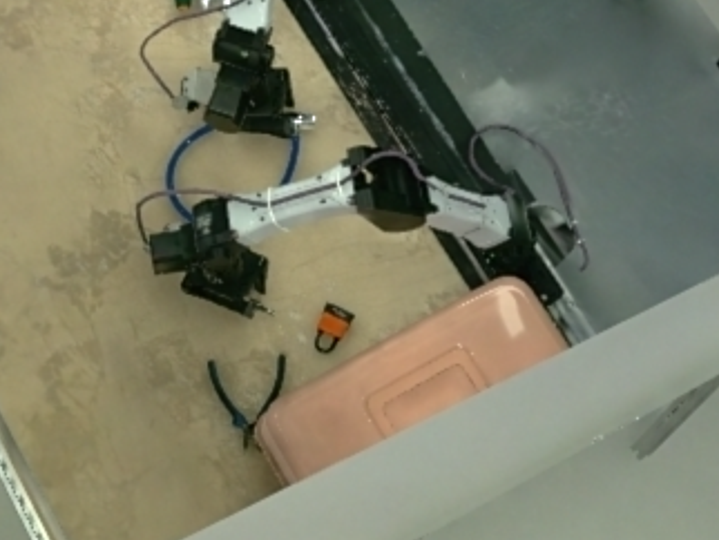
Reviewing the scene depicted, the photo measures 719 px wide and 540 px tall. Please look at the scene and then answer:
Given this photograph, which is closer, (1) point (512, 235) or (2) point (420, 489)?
(2) point (420, 489)

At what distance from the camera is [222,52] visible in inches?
93.56

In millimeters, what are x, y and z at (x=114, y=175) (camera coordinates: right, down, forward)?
(-375, -145, 2593)

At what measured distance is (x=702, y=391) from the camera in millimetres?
2847

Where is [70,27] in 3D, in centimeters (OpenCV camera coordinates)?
(-46.0, -38.6, 267.1)

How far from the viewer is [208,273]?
239.9cm

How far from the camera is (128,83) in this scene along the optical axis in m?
2.646

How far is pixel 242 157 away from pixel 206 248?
1.238 ft

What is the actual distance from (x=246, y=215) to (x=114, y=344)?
0.376 metres

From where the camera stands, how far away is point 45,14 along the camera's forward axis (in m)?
2.676

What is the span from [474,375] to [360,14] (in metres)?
0.697

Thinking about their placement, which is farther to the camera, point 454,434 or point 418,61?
point 418,61

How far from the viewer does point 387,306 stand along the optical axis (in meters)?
2.555

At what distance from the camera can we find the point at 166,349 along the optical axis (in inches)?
98.74

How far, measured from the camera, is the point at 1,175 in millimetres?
2579

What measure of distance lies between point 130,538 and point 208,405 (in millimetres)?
223

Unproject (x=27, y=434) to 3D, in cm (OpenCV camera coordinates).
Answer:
(-48.0, 23.8, 245.1)

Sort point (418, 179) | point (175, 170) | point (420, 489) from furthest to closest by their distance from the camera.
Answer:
point (175, 170), point (418, 179), point (420, 489)

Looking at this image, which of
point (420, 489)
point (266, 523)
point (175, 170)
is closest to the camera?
point (266, 523)

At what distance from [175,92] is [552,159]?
1.950ft

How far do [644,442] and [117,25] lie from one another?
4.225 feet

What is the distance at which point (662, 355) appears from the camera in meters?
1.874

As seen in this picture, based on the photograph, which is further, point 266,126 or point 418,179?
point 266,126
